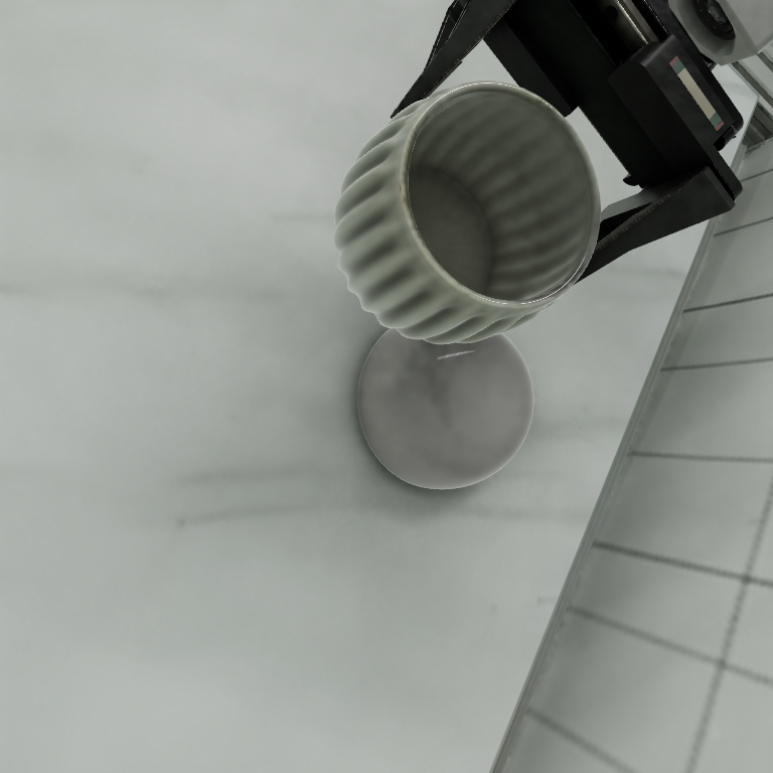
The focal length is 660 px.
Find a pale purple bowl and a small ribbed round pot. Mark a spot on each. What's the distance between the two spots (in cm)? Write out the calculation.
Pale purple bowl: pixel (472, 413), depth ≈ 38.0 cm
Small ribbed round pot: pixel (496, 171), depth ≈ 29.6 cm
Gap across the image ≈ 11.1 cm
Depth gap = 38.0 - 29.6 = 8.4 cm
Total distance = √(gap across the image² + depth gap²) = √(11.1² + 8.4²) = 13.9 cm
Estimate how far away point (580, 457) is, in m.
0.48
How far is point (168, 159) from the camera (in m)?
0.37
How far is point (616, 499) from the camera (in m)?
0.54
